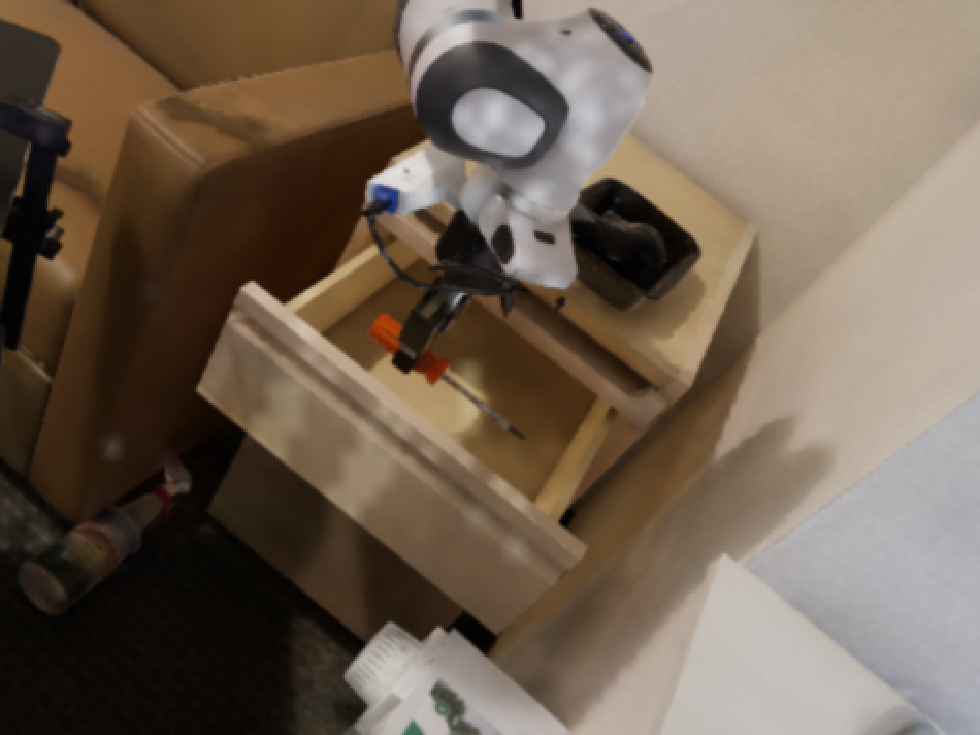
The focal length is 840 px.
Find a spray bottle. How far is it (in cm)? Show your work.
Pixel: (104, 533)
Opposite edges: (29, 600), (185, 469)
Size in the image = √((185 − 29)² + (600 − 469)²) = 204 px
Actual size ≈ 30.7 cm
Distance = focal length × actual size / size in the image = 840 × 30.7 / 204 = 126.4 cm
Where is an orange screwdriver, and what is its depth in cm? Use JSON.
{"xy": [432, 374], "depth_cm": 83.4}
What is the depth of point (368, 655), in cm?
66.7
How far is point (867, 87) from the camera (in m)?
1.125
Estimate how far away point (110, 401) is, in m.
1.029
